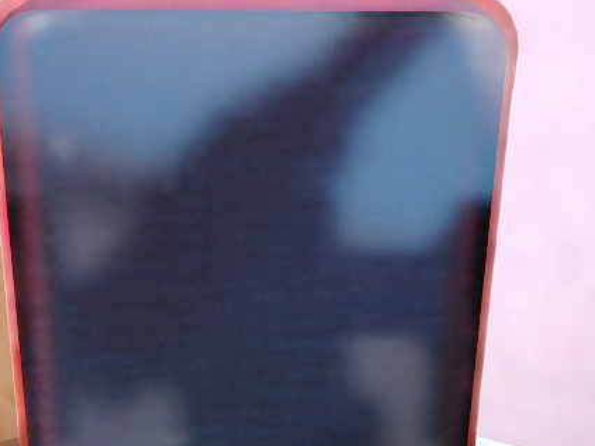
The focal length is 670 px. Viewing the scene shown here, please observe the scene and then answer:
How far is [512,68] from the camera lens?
0.10 metres

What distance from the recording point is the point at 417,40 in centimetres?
9.6

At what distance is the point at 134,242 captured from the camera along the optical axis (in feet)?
0.33

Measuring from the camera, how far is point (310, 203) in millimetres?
101

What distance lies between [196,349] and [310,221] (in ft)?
0.09

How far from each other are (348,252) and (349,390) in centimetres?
2.3

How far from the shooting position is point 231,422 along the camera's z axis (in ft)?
0.36

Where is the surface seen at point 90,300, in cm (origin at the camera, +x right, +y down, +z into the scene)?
(-3.2, 1.2, 10.2)

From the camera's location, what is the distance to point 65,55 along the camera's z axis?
9.3 cm

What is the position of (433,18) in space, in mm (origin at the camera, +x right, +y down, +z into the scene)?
(19, -28, 96)

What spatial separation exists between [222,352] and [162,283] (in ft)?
0.05

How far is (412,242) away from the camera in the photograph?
0.341ft

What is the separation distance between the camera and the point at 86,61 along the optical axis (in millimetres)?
93
